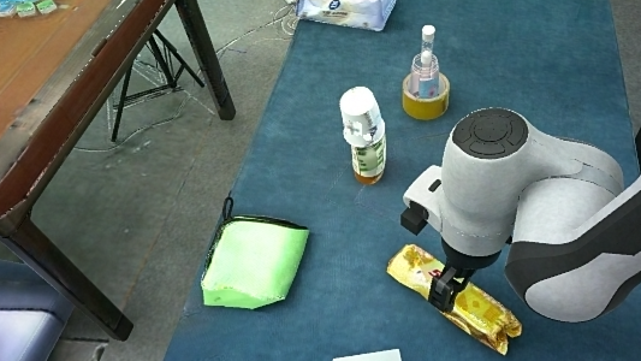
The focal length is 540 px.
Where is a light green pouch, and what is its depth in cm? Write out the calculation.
Location: (235, 259)
Edges: (238, 306), (267, 216)
Apparent span = sqrt((267 - 238)^2 + (306 - 216)^2) = 95 px
Physical span ≈ 16.2 cm
Distance from the camera = focal length * physical span / apparent span = 540 * 16.2 / 95 = 92.1 cm
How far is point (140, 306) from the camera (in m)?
1.729
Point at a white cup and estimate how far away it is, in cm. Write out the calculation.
Location: (362, 123)
Edges: (357, 86), (366, 146)
Apparent span = sqrt((366 - 357)^2 + (146 - 86)^2) = 61 px
Physical span ≈ 10.2 cm
Distance from the camera = focal length * physical span / apparent span = 540 * 10.2 / 61 = 90.3 cm
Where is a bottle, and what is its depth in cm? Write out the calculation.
Location: (367, 160)
Edges: (352, 157), (385, 157)
Apparent span = 385 - 352 = 33 px
Physical span ≈ 5.9 cm
Distance from the camera = focal length * physical span / apparent span = 540 * 5.9 / 33 = 96.5 cm
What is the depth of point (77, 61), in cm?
133.9
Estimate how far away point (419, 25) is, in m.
1.270
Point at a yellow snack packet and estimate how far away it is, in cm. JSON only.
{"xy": [472, 317], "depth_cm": 76.4}
